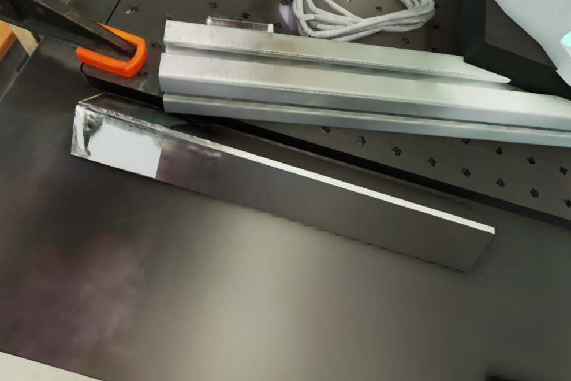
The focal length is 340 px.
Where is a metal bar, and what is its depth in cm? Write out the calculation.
Location: (161, 132)
Edges: (74, 119), (488, 242)
Apparent span = sqrt((488 - 74)**2 + (242 - 119)**2) = 432 px
Physical span ~ 26.0 cm
Distance from the camera = focal length * physical span / apparent span = 340 * 26.0 / 432 = 20.5 cm
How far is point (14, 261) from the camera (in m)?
0.182
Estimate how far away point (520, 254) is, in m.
0.229
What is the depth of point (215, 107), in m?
0.207
